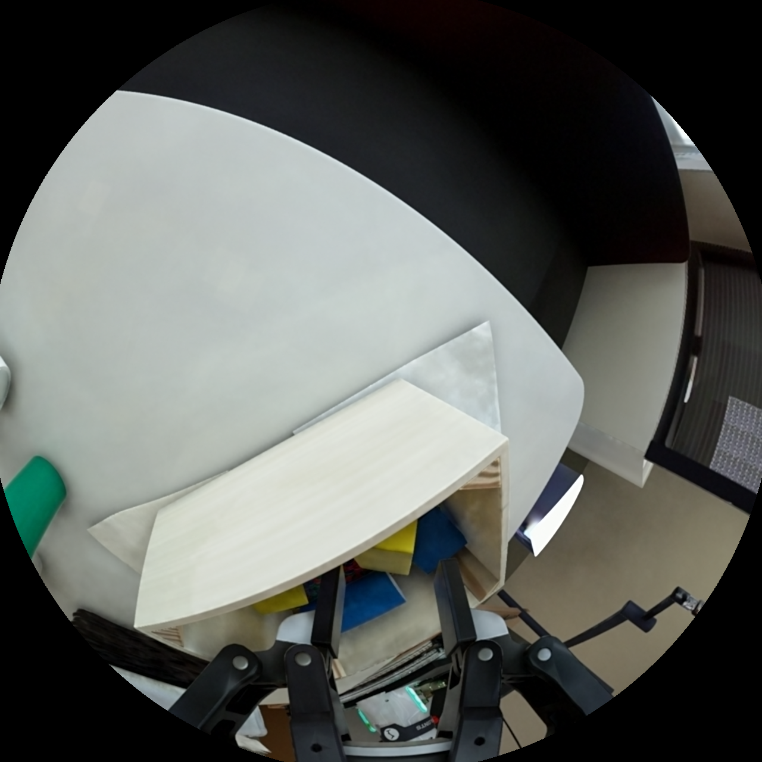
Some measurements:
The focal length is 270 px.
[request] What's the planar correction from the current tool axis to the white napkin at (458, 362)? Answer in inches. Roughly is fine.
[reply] 1 inch right, 3 inches up
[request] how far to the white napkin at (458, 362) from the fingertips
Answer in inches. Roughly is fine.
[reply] 4 inches
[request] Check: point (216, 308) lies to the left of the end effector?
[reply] Yes
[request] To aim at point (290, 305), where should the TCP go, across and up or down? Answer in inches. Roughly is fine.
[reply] 1 inch to the left; 4 inches up
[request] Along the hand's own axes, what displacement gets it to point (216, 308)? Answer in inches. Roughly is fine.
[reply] 2 inches left, 4 inches up, 1 inch forward
